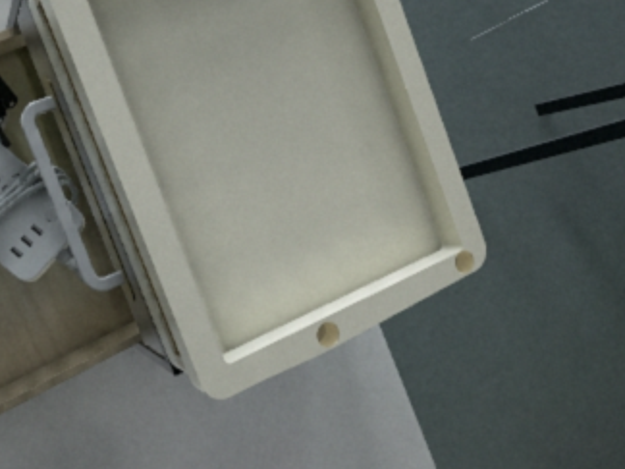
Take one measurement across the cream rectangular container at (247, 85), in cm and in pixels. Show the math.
Physical span ≈ 27.9 cm
Opposite edges: (98, 181), (422, 66)
Apparent span = √((422 - 98)² + (181 - 66)²) = 344 px
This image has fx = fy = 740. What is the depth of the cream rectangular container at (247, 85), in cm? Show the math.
Distance from the camera = focal length × physical span / apparent span = 740 × 27.9 / 344 = 60.0 cm
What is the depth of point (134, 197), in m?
0.51
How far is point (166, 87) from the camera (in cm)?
55.3
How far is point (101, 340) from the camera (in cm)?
76.3
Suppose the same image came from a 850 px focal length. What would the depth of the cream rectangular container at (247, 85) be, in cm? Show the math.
Distance from the camera = focal length × physical span / apparent span = 850 × 27.9 / 344 = 68.9 cm
